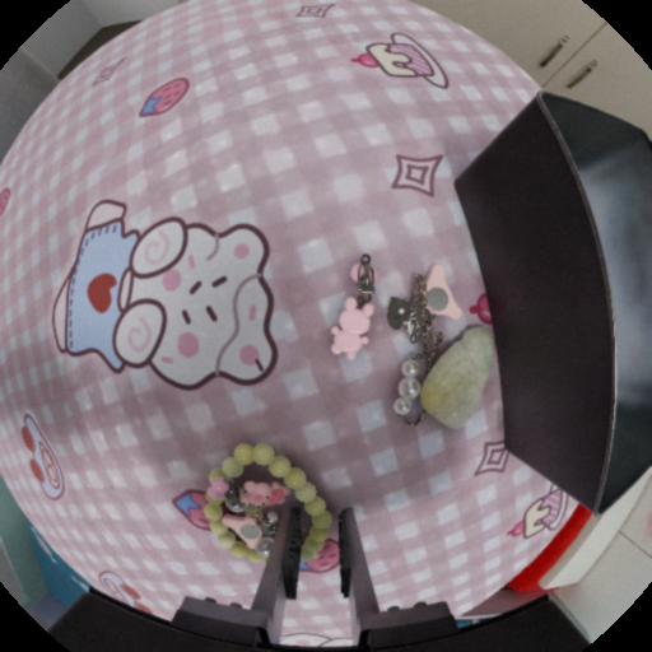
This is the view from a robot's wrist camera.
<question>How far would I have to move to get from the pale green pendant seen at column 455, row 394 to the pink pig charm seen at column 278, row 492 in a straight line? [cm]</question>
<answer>Approximately 8.7cm.</answer>
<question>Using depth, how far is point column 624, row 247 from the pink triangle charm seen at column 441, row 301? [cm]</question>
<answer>That's roughly 12.3cm.</answer>
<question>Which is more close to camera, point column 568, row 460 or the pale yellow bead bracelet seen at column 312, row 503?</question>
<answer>Pretty sure it's point column 568, row 460.</answer>
